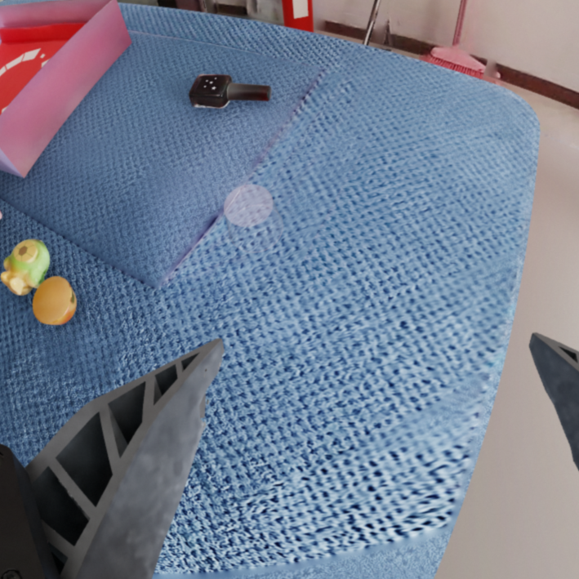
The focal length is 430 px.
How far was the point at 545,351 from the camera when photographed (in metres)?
0.094

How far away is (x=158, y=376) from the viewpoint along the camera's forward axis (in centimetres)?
9.3

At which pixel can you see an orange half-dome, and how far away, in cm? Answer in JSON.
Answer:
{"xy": [50, 310], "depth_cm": 30.2}

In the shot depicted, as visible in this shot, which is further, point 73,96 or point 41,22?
point 41,22

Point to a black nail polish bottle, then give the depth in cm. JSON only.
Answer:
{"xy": [207, 91], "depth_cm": 37.3}

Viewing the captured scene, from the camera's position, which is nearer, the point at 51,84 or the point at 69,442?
the point at 69,442

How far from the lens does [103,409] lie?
78 mm

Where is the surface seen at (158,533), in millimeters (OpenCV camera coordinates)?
(-27, 48, 73)

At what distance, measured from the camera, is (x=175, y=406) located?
0.084m

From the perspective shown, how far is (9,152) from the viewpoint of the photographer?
13.88 inches

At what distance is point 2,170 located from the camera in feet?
1.280

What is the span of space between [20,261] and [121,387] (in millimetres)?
300

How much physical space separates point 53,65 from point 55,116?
0.056m

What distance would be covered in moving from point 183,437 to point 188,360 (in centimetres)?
2.0

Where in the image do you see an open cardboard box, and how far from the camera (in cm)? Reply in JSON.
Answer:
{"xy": [69, 65], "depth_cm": 38.0}

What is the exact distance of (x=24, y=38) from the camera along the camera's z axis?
485mm

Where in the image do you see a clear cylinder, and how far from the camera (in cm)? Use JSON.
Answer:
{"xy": [251, 216], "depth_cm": 29.5}

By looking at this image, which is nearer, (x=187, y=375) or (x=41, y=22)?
(x=187, y=375)

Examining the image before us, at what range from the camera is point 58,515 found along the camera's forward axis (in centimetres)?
6.5

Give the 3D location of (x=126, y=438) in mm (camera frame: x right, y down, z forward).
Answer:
(-35, 33, 85)
